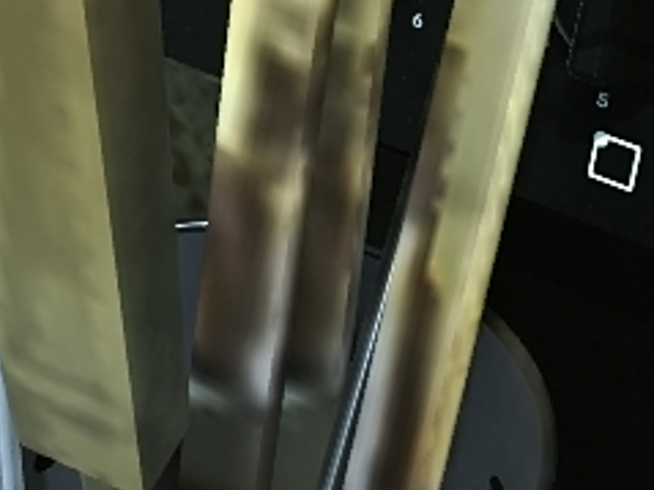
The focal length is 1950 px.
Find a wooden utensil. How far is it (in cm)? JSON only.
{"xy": [250, 225], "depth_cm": 38.1}
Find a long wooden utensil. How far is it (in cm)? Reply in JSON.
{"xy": [86, 327], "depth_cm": 21.9}
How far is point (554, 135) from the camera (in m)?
0.47
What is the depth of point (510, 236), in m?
0.54
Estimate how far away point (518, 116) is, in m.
0.37
